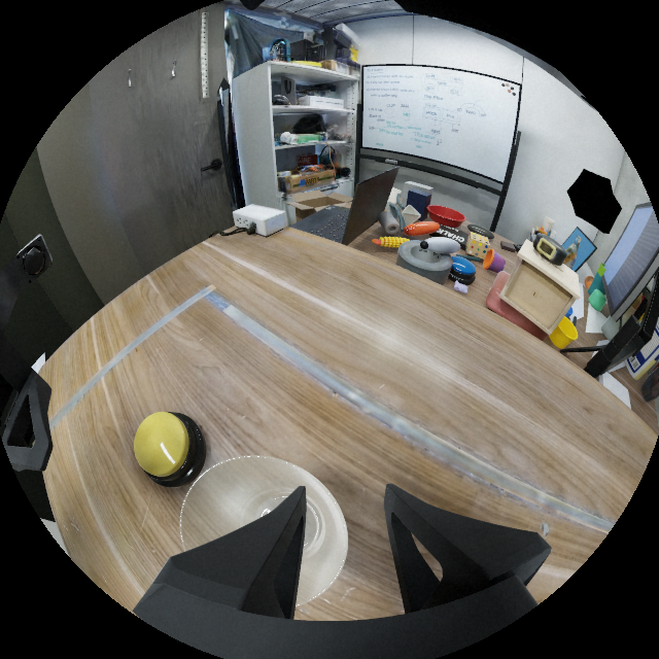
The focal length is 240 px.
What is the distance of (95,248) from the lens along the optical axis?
0.869 metres

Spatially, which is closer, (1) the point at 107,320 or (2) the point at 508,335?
(2) the point at 508,335

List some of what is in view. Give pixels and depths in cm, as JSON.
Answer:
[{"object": "laptop", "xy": [334, 221], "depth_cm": 71.8}, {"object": "pale grey ellipsoid", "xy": [437, 246], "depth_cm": 49.4}, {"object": "wooden box", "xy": [532, 289], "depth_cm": 33.7}, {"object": "tape measure", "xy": [548, 248], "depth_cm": 29.4}]

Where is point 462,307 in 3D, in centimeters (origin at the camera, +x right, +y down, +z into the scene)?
(22.3, -3.7, 35.5)

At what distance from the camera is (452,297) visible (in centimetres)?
37.2

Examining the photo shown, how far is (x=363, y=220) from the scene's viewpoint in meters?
0.599

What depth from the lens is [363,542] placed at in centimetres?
15.2

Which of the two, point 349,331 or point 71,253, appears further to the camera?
point 71,253

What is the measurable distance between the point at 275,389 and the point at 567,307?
0.512 metres

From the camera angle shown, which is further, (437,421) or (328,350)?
(328,350)

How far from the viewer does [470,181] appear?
1.227 meters

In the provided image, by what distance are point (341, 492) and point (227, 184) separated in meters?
1.915

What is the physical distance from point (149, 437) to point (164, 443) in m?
0.021

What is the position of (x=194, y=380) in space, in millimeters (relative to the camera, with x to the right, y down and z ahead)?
(-172, 65, 265)

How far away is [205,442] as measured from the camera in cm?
21.2

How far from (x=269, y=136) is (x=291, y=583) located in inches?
68.61

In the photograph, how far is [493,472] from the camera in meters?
0.182

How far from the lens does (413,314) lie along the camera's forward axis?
0.342 m
